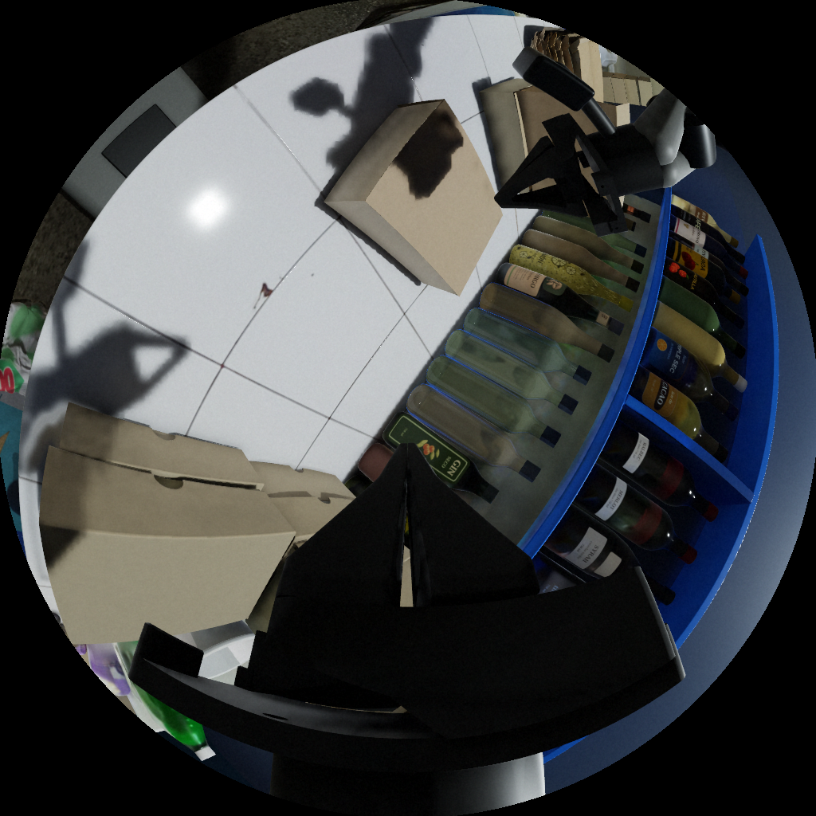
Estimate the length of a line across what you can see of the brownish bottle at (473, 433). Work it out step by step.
Real size ≈ 6.9 cm
Opposite edges: (463, 450), (483, 419)
Size in the image = √((483 - 463)² + (450 - 419)²) = 37 px
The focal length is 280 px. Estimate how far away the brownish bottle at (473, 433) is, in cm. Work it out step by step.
Depth = focal length · real size / size in the image = 280 · 6.9 / 37 = 52.2 cm
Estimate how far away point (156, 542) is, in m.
0.116
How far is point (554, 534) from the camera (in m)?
0.375
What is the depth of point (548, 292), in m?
0.527
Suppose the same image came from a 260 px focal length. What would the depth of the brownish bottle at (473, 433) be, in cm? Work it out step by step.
Depth = focal length · real size / size in the image = 260 · 6.9 / 37 = 48.5 cm
